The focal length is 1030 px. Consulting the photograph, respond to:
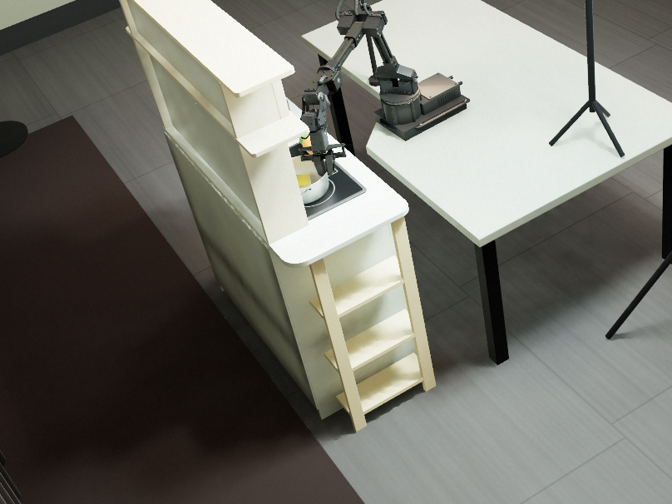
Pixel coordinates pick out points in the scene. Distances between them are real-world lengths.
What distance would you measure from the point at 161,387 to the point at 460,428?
2.584 ft

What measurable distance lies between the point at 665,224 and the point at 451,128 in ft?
1.98

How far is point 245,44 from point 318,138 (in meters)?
0.27

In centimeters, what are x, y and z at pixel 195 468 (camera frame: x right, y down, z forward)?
(-33.1, 50.8, 242.2)

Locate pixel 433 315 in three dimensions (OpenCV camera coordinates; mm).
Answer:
(254, 165, 2667)

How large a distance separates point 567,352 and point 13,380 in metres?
1.46

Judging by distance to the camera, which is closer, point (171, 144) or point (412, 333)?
point (412, 333)

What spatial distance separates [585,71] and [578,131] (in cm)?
27.1

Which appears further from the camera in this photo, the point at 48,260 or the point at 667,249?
the point at 48,260

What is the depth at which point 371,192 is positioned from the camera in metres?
2.19

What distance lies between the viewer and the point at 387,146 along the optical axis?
2514 mm

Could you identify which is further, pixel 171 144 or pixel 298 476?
pixel 171 144

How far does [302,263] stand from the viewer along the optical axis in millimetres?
2059

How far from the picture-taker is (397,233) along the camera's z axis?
2.16 metres

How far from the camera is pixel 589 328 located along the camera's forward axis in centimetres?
252.7

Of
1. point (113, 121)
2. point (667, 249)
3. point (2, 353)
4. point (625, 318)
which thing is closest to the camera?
point (625, 318)

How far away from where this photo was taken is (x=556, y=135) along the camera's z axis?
2369mm

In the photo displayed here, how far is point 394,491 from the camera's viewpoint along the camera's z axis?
2.27m

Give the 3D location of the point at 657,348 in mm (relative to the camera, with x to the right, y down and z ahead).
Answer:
(767, 231, 2436)

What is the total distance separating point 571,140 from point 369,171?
507 mm

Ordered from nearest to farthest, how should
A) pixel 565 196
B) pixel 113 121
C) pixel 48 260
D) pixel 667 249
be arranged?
pixel 565 196 < pixel 667 249 < pixel 48 260 < pixel 113 121

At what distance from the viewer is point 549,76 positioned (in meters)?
2.62

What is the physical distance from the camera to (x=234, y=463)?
2410mm
